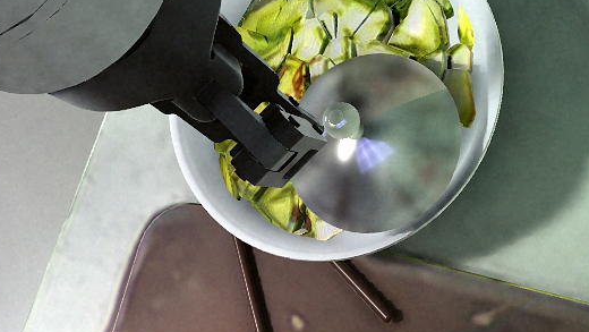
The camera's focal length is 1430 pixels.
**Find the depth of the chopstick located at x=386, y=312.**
~28.4 in

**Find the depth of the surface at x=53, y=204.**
~69.3 in

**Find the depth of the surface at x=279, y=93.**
~20.8 in

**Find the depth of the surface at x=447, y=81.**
~27.3 in

